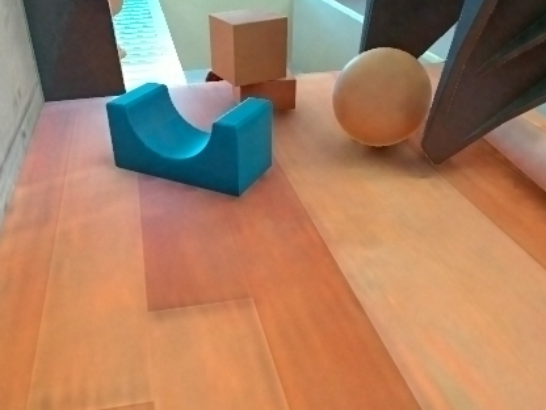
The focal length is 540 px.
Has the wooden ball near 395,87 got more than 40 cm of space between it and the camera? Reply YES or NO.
NO
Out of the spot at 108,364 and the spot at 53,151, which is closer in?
the spot at 108,364
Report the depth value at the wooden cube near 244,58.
Somewhere near 26.3 cm.
